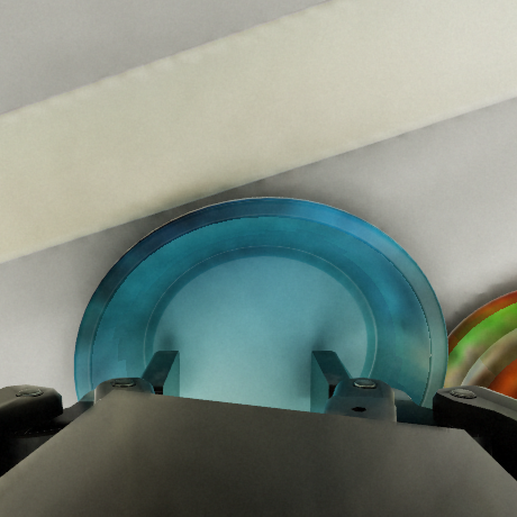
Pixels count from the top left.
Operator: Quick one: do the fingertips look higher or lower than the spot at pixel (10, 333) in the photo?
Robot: The fingertips are lower in the photo.
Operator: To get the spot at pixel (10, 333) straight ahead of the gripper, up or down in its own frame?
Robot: Shift up.
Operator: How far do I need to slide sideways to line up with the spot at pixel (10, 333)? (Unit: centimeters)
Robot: Maybe 6.8 cm to the left.
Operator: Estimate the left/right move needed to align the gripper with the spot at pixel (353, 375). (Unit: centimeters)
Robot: About 3.1 cm to the right, I think.
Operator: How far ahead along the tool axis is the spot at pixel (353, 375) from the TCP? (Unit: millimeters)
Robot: That'd be 5 mm.
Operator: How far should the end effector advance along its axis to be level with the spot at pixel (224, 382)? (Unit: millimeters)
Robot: Approx. 6 mm.
